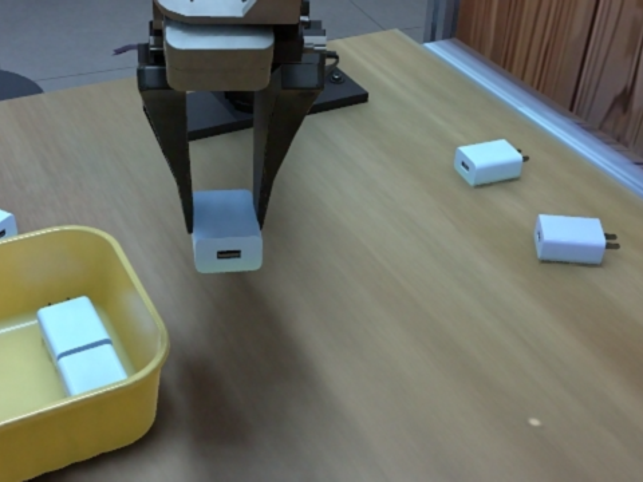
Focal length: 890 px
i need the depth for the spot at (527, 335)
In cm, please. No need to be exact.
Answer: 63 cm from the camera.
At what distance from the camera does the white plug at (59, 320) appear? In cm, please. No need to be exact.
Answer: Its depth is about 59 cm.
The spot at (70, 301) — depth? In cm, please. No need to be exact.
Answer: The spot at (70, 301) sits about 60 cm away.
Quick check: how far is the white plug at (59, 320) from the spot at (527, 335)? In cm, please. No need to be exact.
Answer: approx 32 cm
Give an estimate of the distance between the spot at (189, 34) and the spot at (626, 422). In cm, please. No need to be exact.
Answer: Somewhere around 38 cm.
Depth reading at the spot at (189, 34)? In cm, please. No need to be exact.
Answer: 34 cm or so.
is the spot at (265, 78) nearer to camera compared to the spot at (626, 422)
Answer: yes
